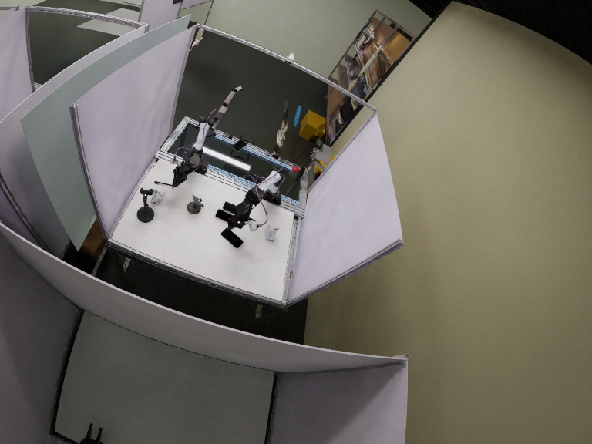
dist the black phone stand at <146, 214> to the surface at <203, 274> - 0.52 metres
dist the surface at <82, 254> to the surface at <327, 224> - 2.20 metres
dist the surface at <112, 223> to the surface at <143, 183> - 0.37 metres
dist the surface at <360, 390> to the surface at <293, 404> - 0.51 metres
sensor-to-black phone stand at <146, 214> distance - 1.42 metres
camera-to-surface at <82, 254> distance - 1.82 metres
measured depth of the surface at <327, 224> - 1.58 metres
